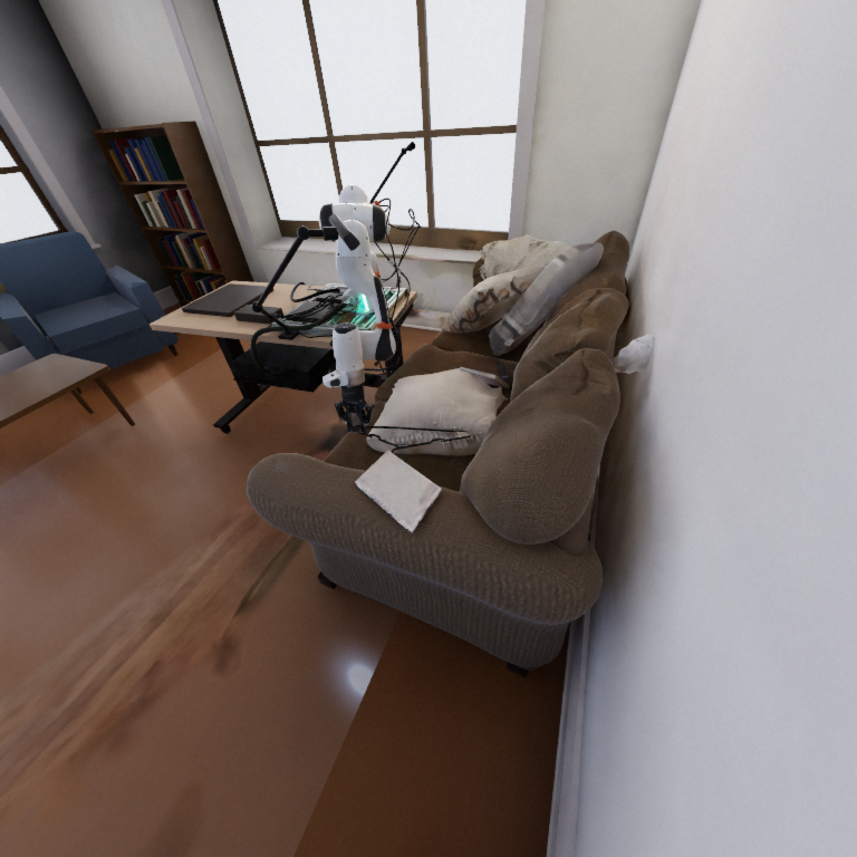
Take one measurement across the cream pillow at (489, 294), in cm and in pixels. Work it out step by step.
Physical size ≈ 21.2 cm
Endpoints: (477, 283), (507, 310)
Size in the image = √((507 − 477)² + (310 − 283)²) = 40 px
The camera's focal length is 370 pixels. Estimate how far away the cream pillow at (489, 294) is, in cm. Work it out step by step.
Depth = focal length × physical size ÷ size in the image = 370 × 21.2 ÷ 40 = 196.1 cm
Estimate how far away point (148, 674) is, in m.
1.277
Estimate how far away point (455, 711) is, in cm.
114.6
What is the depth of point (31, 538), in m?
1.751
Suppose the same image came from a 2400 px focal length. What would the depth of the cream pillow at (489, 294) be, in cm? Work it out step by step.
Depth = focal length × physical size ÷ size in the image = 2400 × 21.2 ÷ 40 = 1272.0 cm
